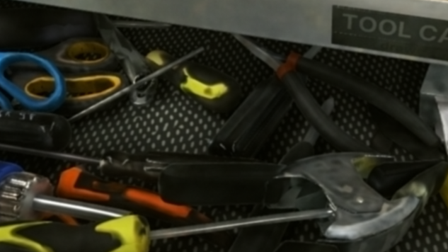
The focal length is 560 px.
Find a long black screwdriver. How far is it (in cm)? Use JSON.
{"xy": [55, 131], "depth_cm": 31.9}
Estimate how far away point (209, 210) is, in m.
0.31
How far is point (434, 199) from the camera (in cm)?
31.5
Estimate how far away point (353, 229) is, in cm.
25.5
